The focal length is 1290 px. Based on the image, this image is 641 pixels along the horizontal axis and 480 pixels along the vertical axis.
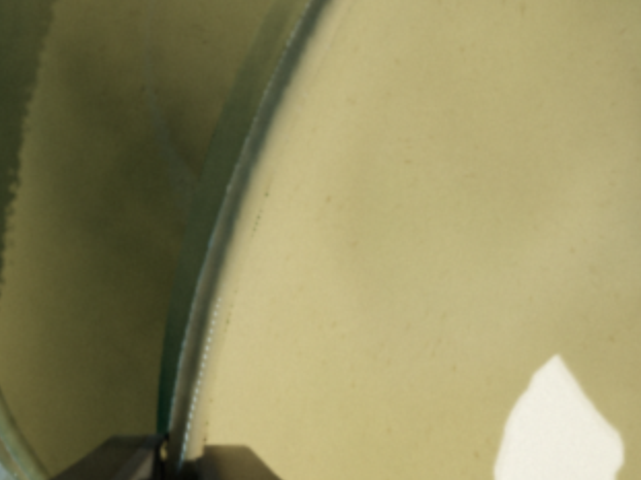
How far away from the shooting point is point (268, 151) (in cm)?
12.2

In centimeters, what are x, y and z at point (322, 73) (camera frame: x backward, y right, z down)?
(-20.0, 0.0, -2.6)

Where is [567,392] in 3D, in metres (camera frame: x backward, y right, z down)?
(-0.272, 0.051, 0.032)

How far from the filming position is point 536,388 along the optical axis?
0.882 ft

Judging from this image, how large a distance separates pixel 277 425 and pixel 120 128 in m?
0.09

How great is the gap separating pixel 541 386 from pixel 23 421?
0.361 feet

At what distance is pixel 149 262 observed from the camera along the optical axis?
281 mm

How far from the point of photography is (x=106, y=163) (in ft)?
0.89

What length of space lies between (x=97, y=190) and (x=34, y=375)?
0.181ft

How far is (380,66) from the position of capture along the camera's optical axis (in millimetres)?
218

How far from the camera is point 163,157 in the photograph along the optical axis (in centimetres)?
28.8

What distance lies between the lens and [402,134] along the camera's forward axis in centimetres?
22.9

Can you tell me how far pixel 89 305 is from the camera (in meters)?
0.26

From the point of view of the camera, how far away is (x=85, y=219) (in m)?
0.26

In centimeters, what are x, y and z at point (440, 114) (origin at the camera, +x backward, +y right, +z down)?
(-23.3, 2.1, -2.3)
